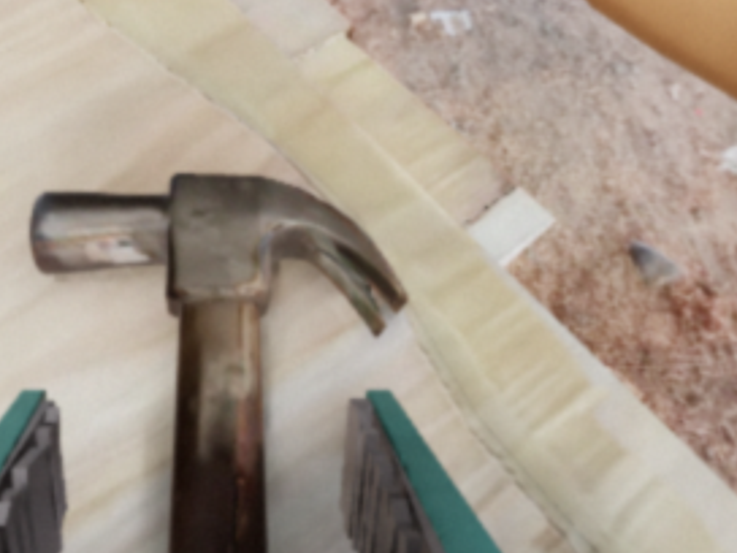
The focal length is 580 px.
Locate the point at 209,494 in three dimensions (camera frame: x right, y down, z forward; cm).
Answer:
(-4.5, 5.9, 14.8)

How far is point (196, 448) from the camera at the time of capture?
6.00 inches

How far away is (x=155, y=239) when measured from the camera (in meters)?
0.178

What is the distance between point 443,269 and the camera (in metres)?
0.246

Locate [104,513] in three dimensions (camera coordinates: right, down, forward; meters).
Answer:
(-0.082, 0.073, 0.158)

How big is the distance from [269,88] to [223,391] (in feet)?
0.517

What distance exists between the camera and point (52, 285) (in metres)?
0.183

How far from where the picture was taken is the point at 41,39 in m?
0.229

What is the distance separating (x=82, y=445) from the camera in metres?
0.164

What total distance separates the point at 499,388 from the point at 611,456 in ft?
0.139

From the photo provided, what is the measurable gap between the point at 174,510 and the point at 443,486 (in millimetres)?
99

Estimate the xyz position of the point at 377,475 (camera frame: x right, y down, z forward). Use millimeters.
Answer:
(0, 27, 81)

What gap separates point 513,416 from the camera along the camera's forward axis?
0.741 ft

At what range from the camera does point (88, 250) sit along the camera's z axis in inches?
6.71

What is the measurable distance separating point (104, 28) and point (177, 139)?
71 millimetres

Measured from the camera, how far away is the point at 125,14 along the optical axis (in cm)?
25.9
